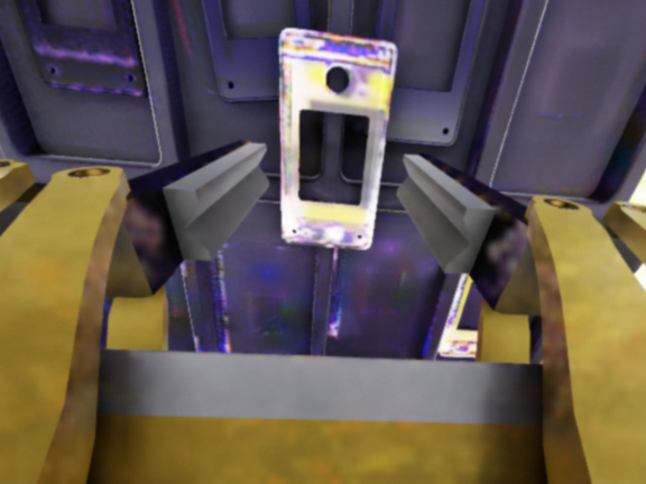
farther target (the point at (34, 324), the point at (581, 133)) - The point at (581, 133)
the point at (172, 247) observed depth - 66mm
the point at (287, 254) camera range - 176mm
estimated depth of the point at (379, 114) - 122mm
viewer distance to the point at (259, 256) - 178mm
